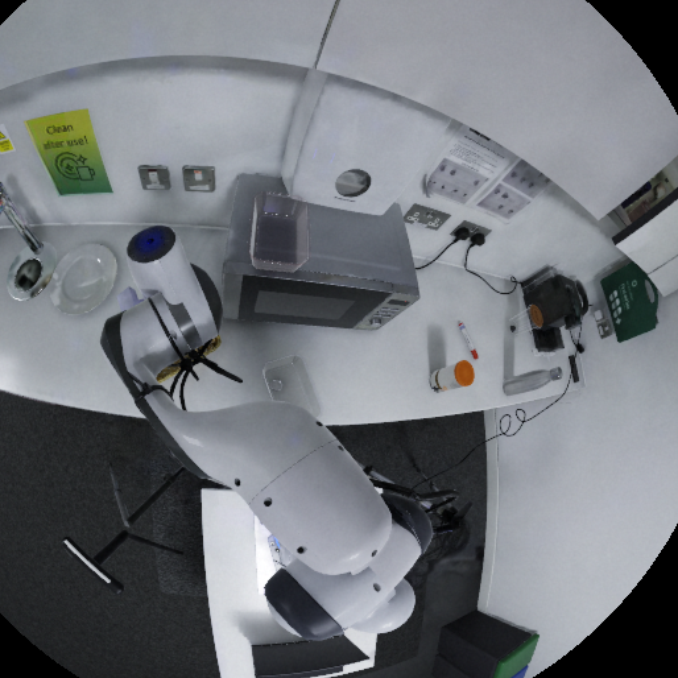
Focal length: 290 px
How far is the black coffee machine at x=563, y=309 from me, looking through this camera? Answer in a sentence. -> The black coffee machine at x=563, y=309 is at a depth of 102.7 centimeters.
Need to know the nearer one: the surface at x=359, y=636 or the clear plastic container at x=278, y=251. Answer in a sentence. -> Weighing the surface at x=359, y=636 against the clear plastic container at x=278, y=251 for camera distance, the nearer is the clear plastic container at x=278, y=251.
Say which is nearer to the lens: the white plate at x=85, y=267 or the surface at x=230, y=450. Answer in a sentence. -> Between the white plate at x=85, y=267 and the surface at x=230, y=450, the one closer to the camera is the surface at x=230, y=450.
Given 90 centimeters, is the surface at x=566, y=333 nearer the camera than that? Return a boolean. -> false
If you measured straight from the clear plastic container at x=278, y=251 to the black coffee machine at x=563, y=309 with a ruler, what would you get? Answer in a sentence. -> In the real scene, the clear plastic container at x=278, y=251 and the black coffee machine at x=563, y=309 are separated by 121.6 centimeters, point to point.
